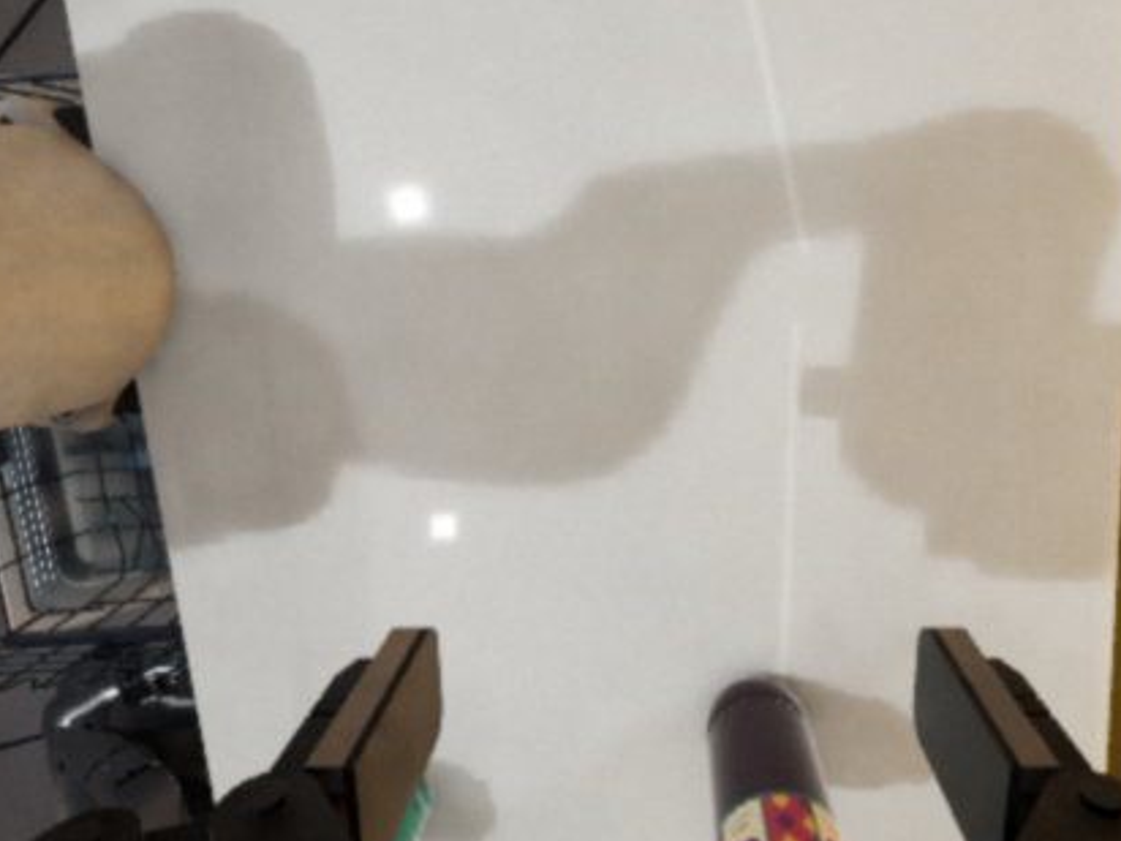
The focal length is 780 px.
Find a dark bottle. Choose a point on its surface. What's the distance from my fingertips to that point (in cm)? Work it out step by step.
Where the fingertips would meet: pixel (677, 655), depth ≈ 14.6 cm
Dark bottle: pixel (757, 725), depth ≈ 43.0 cm
Ahead = object depth - fingertip depth = 43.0 - 14.6 = 28.4 cm
Right of the fingertips ≈ 4.8 cm
Down from the fingertips ≈ 14.5 cm
Distance = sqrt(ahead^2 + right^2 + down^2) = sqrt(28.4^2 + 4.8^2 + 14.5^2) = 32.2 cm
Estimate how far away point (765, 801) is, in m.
0.374
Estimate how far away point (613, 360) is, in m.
0.447
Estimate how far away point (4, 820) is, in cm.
146.8
